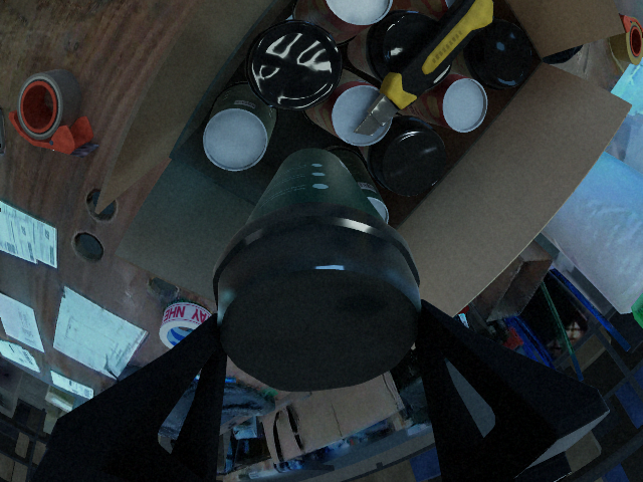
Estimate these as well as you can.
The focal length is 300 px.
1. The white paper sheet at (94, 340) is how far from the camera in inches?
~21.4 inches
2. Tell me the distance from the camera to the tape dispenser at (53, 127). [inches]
~10.0 inches
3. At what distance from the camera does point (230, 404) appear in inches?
~27.7 inches
